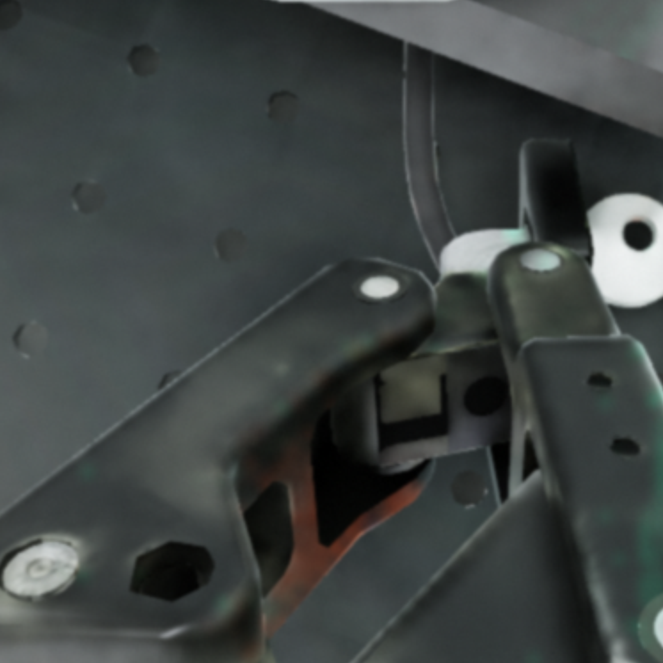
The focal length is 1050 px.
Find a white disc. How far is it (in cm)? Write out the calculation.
Position in the image: (623, 271)
Opposite edges: (632, 193), (643, 305)
Size in pixels = sqrt((643 - 632)**2 + (305 - 193)**2) = 113 px
Physical size ~ 1.9 cm
Distance from the camera = focal length * physical size / size in pixels = 1050 * 1.9 / 113 = 17.7 cm
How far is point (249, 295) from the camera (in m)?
0.17
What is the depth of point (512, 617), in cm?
7.8
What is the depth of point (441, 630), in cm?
7.7
